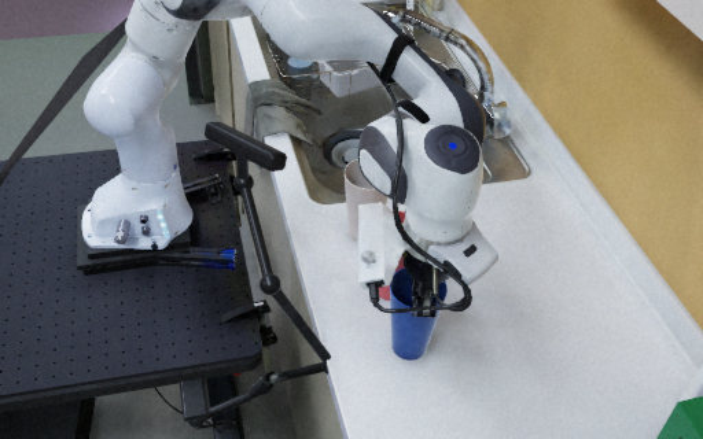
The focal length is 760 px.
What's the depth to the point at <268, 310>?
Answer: 1.48 meters
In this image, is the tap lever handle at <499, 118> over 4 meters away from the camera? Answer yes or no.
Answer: no
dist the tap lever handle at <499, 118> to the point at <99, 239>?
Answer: 0.87 meters
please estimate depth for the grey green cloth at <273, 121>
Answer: 1.74 meters
